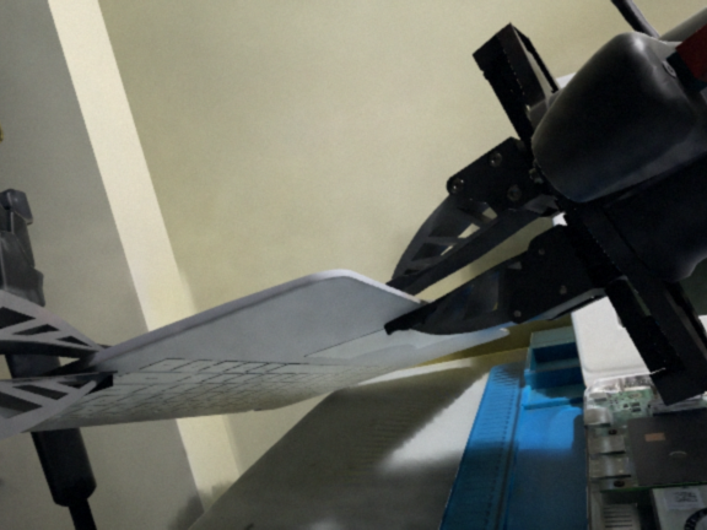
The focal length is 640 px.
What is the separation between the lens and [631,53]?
152 mm

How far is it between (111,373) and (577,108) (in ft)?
0.553

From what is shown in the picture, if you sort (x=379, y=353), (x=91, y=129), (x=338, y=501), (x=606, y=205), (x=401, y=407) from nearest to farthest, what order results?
(x=606, y=205) < (x=338, y=501) < (x=379, y=353) < (x=401, y=407) < (x=91, y=129)

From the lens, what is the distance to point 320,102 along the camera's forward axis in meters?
0.512

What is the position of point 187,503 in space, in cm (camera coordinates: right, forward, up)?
(-14.3, 55.0, -20.6)

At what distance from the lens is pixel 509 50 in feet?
0.795

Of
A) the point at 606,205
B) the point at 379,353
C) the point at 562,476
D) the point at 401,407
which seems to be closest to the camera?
the point at 606,205

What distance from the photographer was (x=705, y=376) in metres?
0.205

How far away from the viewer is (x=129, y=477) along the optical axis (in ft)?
1.857

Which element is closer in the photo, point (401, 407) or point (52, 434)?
point (52, 434)

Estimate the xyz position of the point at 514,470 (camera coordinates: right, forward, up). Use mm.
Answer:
(74, 300, -95)

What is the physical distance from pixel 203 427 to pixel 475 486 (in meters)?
0.340

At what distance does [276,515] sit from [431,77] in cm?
32.4

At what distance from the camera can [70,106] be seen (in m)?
0.513

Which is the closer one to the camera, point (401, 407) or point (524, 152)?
point (524, 152)

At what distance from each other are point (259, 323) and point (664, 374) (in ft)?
0.444

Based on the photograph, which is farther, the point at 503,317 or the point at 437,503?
the point at 437,503

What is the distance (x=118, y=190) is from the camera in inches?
20.91

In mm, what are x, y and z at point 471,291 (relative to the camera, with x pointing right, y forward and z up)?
(45, 249, -10)

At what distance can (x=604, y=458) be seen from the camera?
0.860 ft

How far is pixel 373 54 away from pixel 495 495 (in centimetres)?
33.8

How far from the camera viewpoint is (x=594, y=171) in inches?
6.50

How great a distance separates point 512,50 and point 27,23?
0.436 metres
